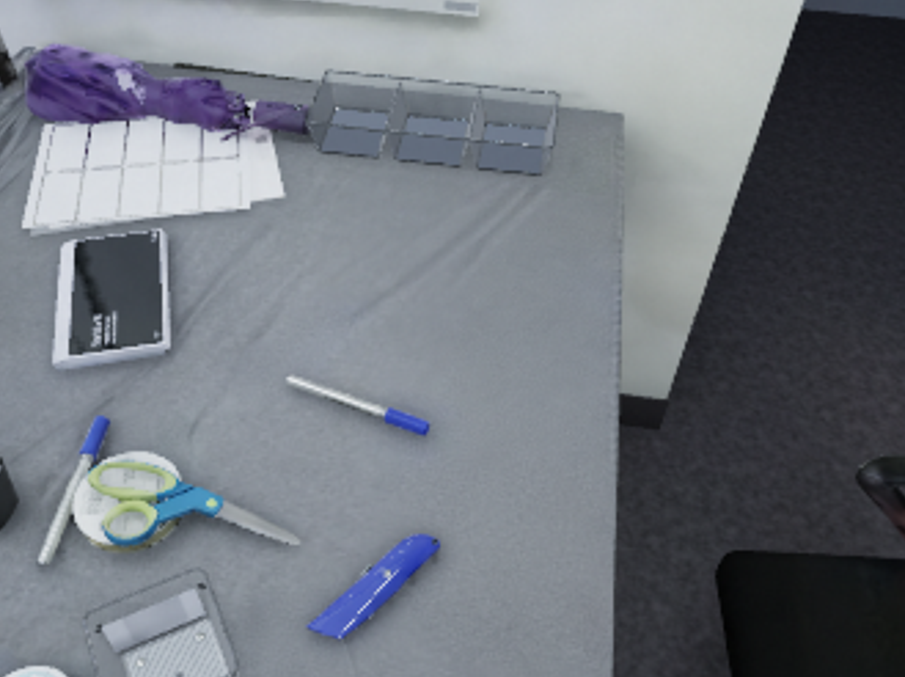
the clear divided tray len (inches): 13.2
